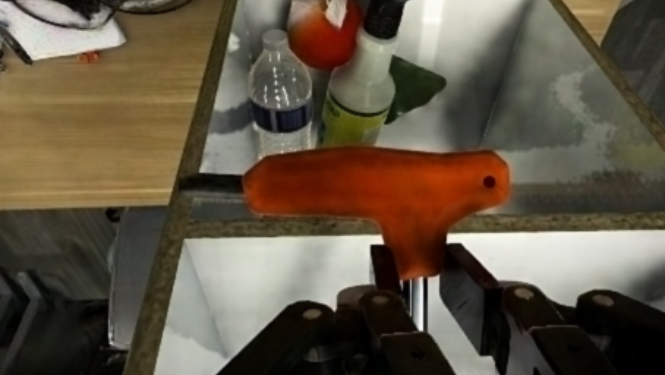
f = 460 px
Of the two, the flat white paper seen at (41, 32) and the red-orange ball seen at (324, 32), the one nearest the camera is the red-orange ball.
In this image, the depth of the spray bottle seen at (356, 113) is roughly 457 millimeters.
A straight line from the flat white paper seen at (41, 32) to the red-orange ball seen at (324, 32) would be 640 millimeters long.
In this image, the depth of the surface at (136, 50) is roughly 835 millimeters.
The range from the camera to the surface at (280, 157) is 156 millimeters.
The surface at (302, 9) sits 413 millimeters from the camera.
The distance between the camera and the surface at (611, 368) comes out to 87 millimeters.
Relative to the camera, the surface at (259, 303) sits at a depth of 289 millimeters.
